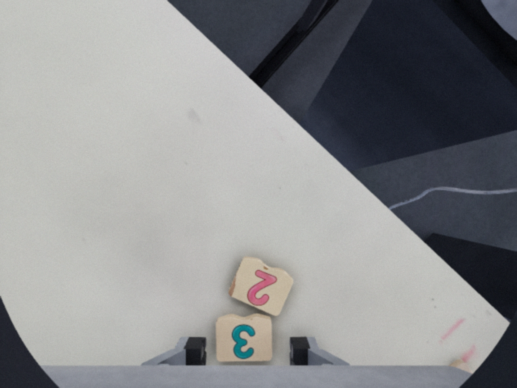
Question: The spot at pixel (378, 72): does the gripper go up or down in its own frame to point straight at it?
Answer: Up

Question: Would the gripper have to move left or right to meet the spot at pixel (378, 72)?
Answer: Right

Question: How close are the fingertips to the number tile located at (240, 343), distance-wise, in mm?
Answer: 14 mm

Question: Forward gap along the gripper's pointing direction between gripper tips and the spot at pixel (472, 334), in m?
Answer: 0.019 m

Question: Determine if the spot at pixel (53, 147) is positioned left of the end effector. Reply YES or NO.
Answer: YES

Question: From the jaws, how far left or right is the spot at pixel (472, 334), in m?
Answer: 0.147 m to the right

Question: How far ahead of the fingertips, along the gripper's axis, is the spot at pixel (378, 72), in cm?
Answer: 11.4 cm

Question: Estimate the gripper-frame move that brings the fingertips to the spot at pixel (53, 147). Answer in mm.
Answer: 128 mm to the left, then 122 mm up, then 19 mm forward

